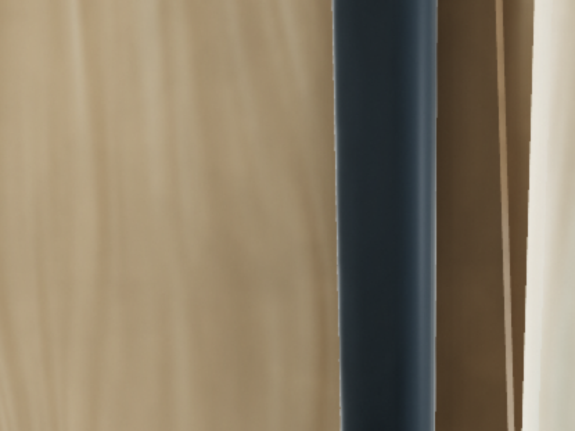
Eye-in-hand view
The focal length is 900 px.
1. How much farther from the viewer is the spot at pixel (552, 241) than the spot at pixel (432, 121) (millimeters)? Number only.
36
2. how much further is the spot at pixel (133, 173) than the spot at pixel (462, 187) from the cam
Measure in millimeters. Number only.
30
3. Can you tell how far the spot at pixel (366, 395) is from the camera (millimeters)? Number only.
100
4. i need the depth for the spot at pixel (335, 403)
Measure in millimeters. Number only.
144
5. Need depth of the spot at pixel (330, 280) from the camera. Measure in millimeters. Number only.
140
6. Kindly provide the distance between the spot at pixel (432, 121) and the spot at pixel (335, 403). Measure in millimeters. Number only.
66
